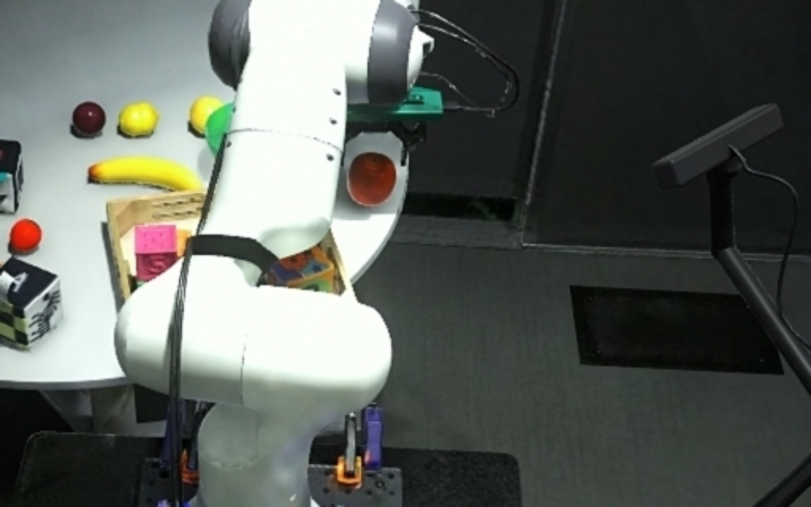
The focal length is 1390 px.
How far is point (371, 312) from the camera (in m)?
1.263
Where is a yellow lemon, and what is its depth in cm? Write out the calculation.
Pixel: (133, 116)
Edges: (119, 122), (159, 116)
Size in pixels = √((159 - 119)² + (122 - 116)²) = 40 px
Physical size ≈ 6.2 cm
Depth = focal length · physical size / size in pixels = 1390 · 6.2 / 40 = 215.4 cm
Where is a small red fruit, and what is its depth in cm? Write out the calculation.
Pixel: (22, 240)
Edges: (9, 235), (40, 235)
Size in pixels = 40 - 9 = 31 px
Physical size ≈ 4.2 cm
Depth = focal length · physical size / size in pixels = 1390 · 4.2 / 31 = 188.3 cm
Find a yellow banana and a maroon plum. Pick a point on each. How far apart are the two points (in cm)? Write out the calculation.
Yellow banana: at (154, 168), depth ≈ 203.7 cm
Maroon plum: at (92, 116), depth ≈ 210.5 cm
Difference in the image plane ≈ 13.5 cm
Depth difference = 210.5 - 203.7 = 6.8 cm
Distance = √(difference in the image plane² + depth difference²) = √(13.5² + 6.8²) = 15.1 cm
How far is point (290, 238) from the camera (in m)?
1.267
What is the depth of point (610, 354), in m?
2.897
